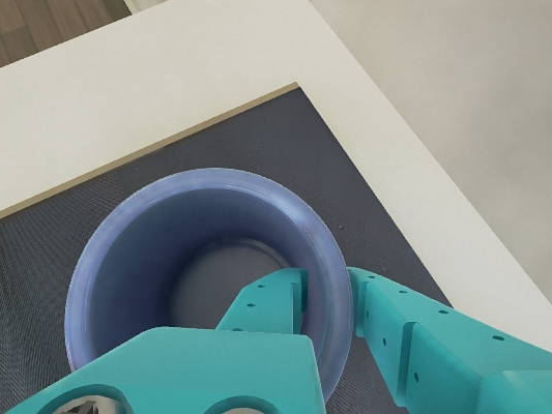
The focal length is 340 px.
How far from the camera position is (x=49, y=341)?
0.539 feet

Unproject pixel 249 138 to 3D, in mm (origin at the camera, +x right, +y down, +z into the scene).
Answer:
(-17, -41, 204)

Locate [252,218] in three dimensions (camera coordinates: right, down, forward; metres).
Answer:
(-0.008, 0.004, 0.117)

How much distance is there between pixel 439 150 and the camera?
0.20m

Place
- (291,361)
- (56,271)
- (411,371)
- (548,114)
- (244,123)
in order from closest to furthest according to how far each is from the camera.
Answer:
(291,361)
(411,371)
(548,114)
(56,271)
(244,123)

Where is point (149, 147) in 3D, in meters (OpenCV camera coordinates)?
(-0.076, -0.036, 0.199)

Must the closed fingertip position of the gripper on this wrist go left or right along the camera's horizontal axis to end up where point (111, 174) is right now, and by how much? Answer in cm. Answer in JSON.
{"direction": "left", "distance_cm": 9.6}

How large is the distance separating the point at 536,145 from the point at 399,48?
84 mm

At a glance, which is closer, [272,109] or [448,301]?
[448,301]

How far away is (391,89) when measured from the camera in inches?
8.30

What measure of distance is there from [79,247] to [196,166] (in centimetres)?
7.8

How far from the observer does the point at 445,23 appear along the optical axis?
158mm

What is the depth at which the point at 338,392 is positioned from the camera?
6.60 inches

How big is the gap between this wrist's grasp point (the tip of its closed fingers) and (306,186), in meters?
0.10

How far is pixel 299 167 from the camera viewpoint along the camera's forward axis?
7.90 inches

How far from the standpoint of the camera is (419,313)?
64 mm

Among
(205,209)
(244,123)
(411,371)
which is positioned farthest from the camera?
(244,123)

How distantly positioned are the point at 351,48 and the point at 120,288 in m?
0.20

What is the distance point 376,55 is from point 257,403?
0.22m

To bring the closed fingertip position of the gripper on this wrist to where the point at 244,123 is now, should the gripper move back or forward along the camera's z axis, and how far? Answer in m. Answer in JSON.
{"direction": "forward", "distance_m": 0.107}

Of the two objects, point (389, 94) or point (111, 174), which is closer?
point (111, 174)

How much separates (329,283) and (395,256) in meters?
0.12

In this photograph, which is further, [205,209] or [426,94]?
[426,94]

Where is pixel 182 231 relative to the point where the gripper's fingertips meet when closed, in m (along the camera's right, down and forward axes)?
(-0.034, -0.011, 0.020)

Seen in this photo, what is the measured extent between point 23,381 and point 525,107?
0.849 ft

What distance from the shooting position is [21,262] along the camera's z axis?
0.571ft

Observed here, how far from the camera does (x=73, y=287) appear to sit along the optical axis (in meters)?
0.08
